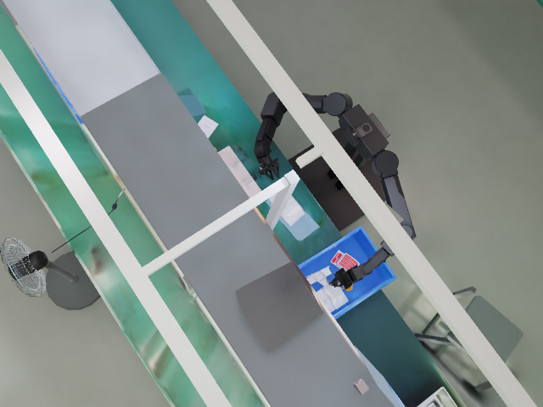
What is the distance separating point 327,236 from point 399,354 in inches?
29.55

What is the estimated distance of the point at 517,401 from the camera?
5.243 ft

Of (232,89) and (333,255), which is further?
(232,89)

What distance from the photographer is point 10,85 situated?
1.833 meters

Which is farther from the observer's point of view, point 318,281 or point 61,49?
point 318,281

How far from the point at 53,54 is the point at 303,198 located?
1512mm

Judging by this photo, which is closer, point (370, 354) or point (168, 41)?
point (370, 354)

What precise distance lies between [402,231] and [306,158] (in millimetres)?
384

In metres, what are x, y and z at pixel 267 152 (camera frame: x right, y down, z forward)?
(-0.020, -0.268, 2.785)

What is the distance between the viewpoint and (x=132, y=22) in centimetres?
328.2

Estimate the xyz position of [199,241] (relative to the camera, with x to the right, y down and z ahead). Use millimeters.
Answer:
(-237, 125, 1766)

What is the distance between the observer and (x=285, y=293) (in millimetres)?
2352

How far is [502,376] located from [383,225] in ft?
1.887

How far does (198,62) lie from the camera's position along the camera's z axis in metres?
3.259

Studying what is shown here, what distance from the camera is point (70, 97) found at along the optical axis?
2.514 metres

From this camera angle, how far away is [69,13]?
263.0 cm

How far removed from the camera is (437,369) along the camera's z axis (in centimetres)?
292.2
